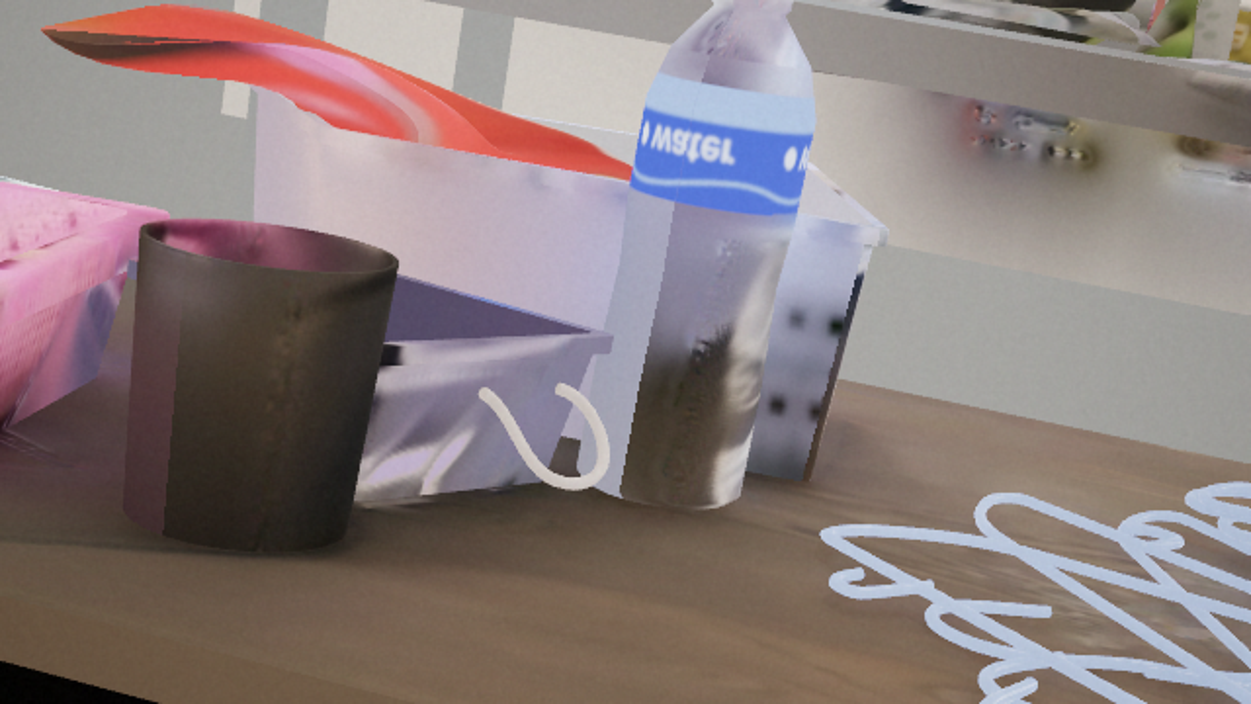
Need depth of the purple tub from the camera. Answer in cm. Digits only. 82.4
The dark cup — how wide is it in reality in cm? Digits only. 8.1
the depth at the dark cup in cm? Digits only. 71.3
